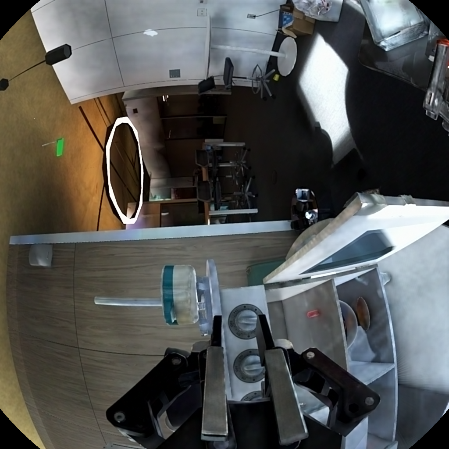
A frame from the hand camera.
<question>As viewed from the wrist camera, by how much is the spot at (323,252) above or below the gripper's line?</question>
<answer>Up: 3.5 centimetres</answer>
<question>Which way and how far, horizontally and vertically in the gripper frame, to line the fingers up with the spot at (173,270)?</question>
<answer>Left: 10.5 centimetres, then down: 5.3 centimetres</answer>
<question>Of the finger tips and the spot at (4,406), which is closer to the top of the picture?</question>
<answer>The finger tips</answer>
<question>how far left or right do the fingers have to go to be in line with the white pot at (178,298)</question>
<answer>Left: 9.0 centimetres</answer>
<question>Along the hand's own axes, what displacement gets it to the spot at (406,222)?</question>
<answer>Right: 18.8 centimetres, then up: 7.6 centimetres, then forward: 2.8 centimetres</answer>
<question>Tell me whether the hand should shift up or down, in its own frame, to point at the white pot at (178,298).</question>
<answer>Down</answer>
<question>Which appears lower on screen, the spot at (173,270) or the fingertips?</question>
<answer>The fingertips</answer>
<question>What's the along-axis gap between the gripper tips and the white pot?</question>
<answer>16.1 centimetres</answer>
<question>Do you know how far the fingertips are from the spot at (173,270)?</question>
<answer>23.4 centimetres</answer>
